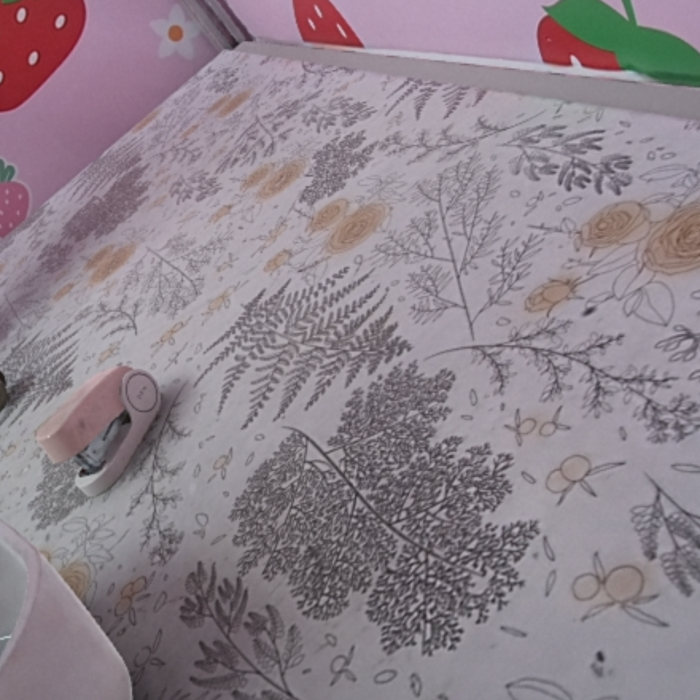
Pixel (414, 513) has a depth from the camera of 0.34m.
The range from the camera to pixel (256, 689) is 0.32m.
The distance from the camera to the pink mini stapler at (110, 396) is 0.50m.
The depth at pixel (113, 295) is 0.70m.
Looking through the camera, pixel (357, 207) is about 0.55m away.
In this photo, of pixel (694, 390) and pixel (347, 393), the more distant one is pixel (347, 393).
